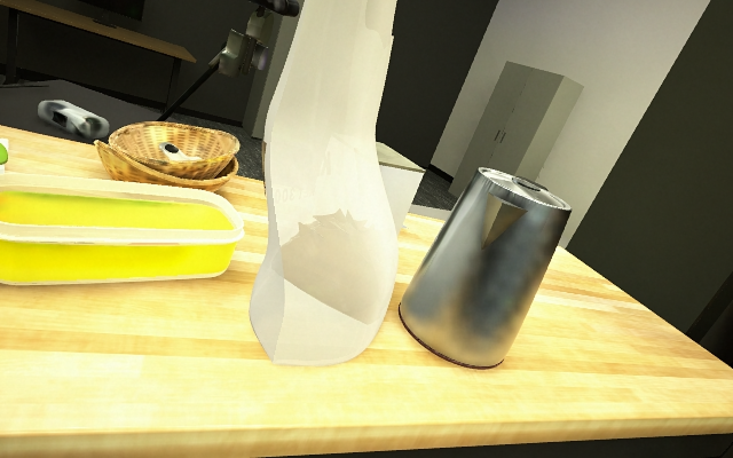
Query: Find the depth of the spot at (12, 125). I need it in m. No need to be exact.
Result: 1.16
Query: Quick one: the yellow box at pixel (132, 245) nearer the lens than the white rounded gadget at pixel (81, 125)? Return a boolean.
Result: true
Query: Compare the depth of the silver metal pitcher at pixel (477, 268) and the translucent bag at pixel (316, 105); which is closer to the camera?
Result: translucent bag
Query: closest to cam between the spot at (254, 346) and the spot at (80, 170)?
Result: spot at (254, 346)
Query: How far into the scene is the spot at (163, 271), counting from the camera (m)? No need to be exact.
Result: 0.46
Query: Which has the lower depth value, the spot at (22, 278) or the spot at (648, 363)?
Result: spot at (22, 278)
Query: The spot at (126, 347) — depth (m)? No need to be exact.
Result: 0.37
